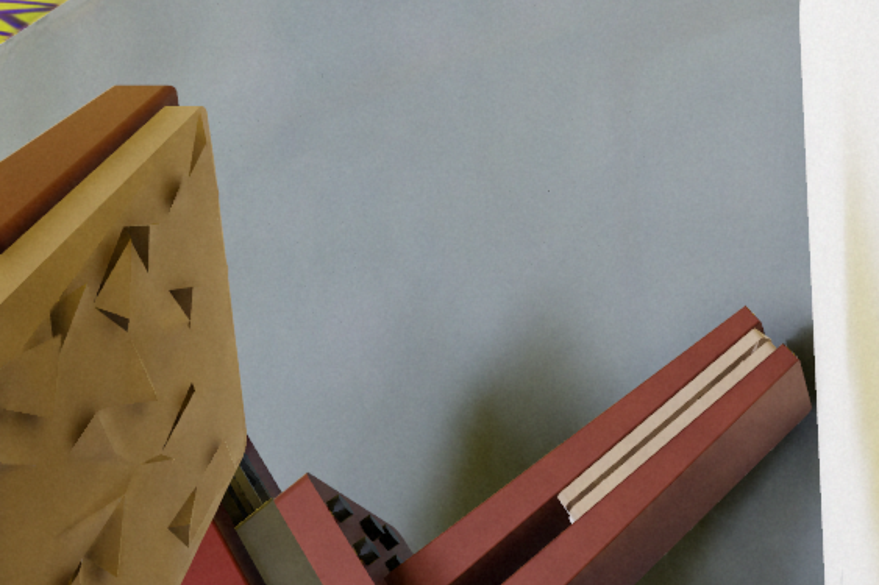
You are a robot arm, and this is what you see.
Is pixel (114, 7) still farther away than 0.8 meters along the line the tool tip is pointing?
no
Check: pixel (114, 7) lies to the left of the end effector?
yes
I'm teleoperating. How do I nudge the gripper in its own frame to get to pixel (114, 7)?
0.168 meters left; 0.066 meters down; 0.339 meters forward
